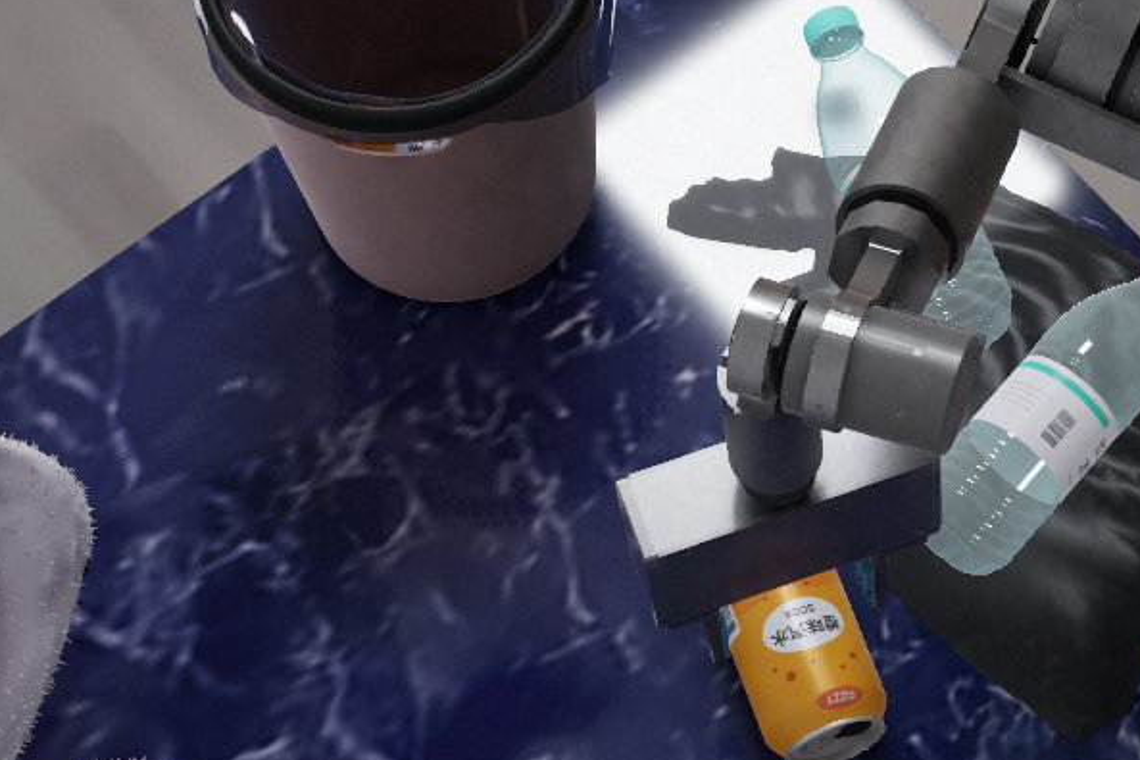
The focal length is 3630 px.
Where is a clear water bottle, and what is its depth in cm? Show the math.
Location: (1031, 433)
Edges: (1013, 373), (1104, 451)
Size in pixels = √((1104 − 1013)² + (451 − 373)²) = 120 px
True size ≈ 6.2 cm
Distance = focal length × true size / size in pixels = 3630 × 6.2 / 120 = 187.6 cm
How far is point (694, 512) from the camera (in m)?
1.659
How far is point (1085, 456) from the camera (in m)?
1.881
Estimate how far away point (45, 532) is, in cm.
185.4
